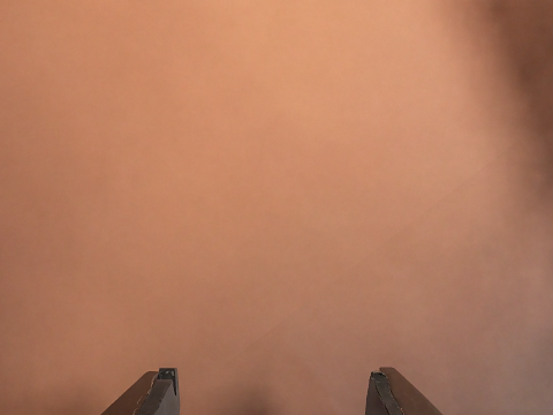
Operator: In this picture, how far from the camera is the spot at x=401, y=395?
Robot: 8.1 cm.
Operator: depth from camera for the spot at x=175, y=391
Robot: 9.3 cm.
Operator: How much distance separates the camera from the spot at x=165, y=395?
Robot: 8.4 cm.
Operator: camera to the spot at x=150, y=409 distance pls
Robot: 7.8 cm.
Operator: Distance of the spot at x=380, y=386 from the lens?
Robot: 8.4 cm.
